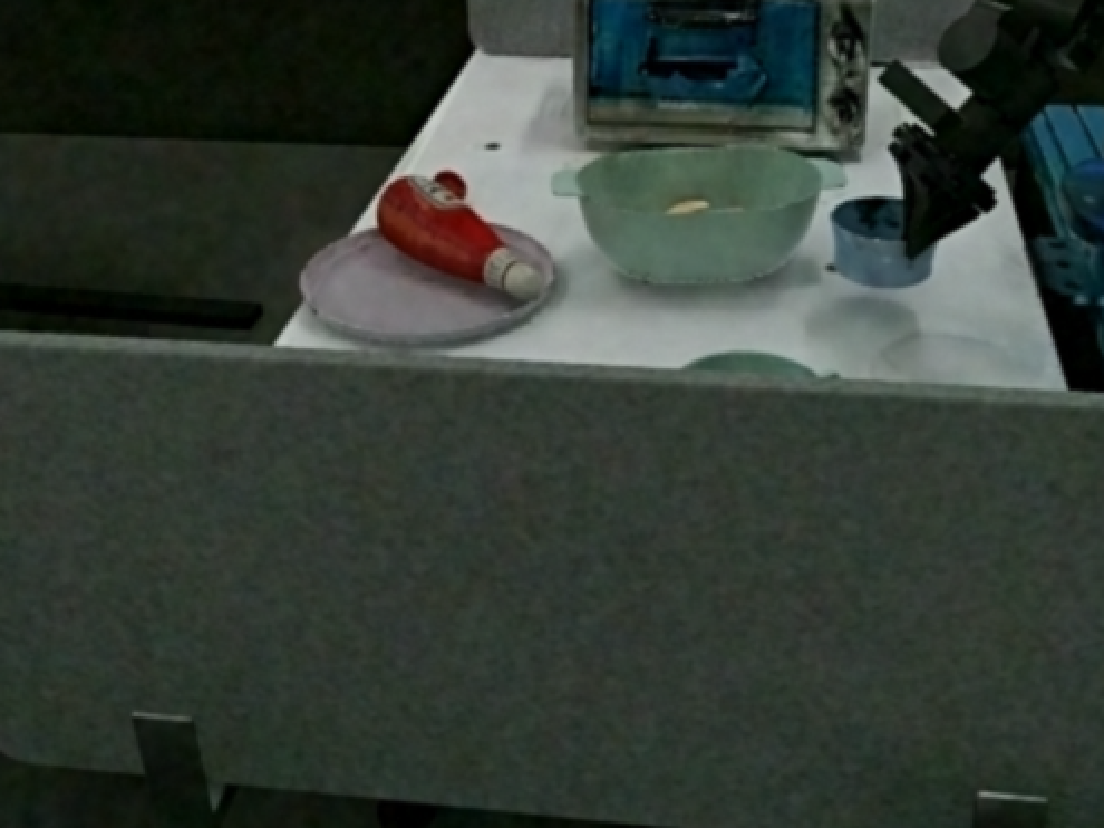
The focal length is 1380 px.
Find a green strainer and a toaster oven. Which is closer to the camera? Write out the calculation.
Green strainer: pixel (643, 235), depth ≈ 139.9 cm
Toaster oven: pixel (766, 32), depth ≈ 170.3 cm
Compare the depths: 139.9 < 170.3
Closer: green strainer
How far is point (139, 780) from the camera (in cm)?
163.4
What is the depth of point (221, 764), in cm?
86.7
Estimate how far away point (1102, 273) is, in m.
1.414
